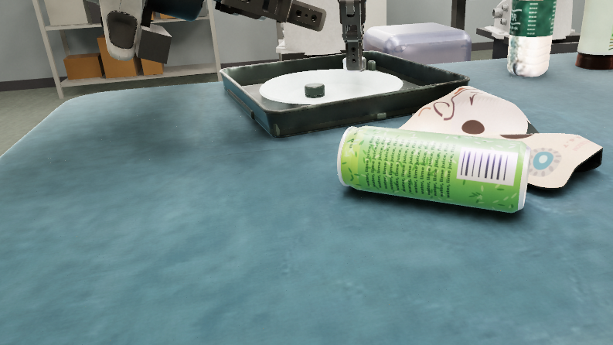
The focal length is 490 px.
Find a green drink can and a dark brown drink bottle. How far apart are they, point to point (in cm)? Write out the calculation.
Green drink can: pixel (451, 165), depth ≈ 36.5 cm
Dark brown drink bottle: pixel (606, 21), depth ≈ 78.2 cm
Offset across the image ≈ 41.1 cm
Depth offset = 78.2 - 36.5 = 41.7 cm
Distance = √(offset across the image² + depth offset²) = √(41.1² + 41.7²) = 58.5 cm
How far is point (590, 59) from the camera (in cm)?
81.4
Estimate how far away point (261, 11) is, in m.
0.439
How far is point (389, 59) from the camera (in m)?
0.815
